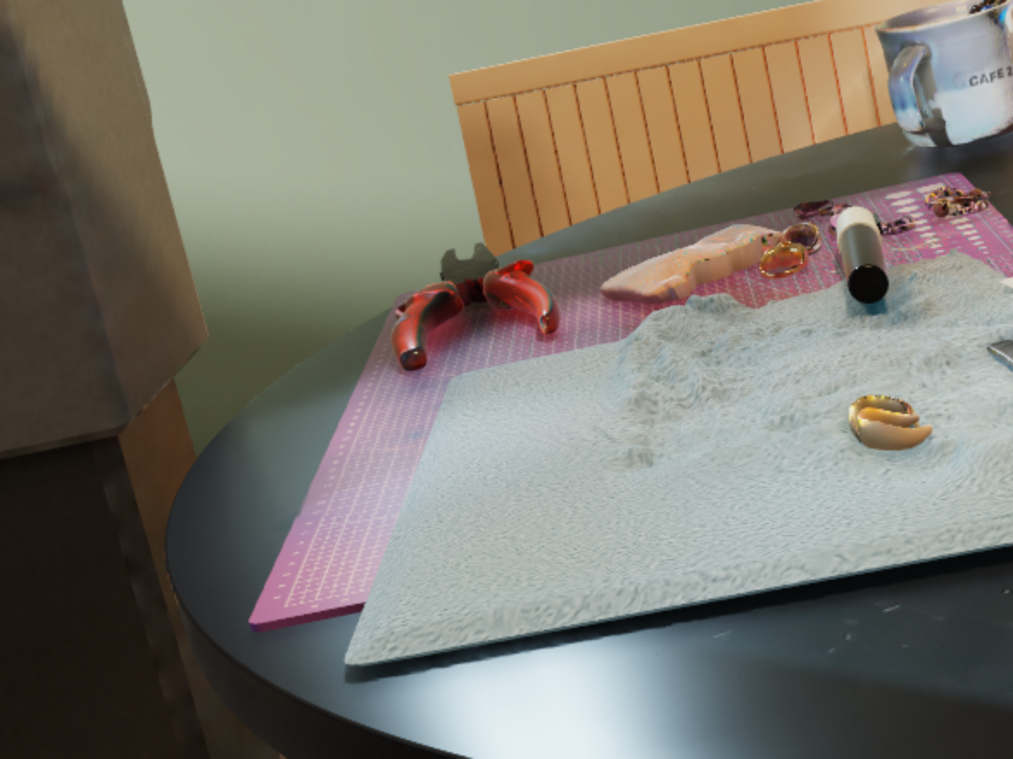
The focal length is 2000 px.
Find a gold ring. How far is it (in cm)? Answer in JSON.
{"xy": [889, 426], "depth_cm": 63.1}
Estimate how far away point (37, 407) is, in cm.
91.4
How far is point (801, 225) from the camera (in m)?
0.948
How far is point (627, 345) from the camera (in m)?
0.827
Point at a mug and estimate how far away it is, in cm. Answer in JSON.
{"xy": [951, 76], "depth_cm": 109.6}
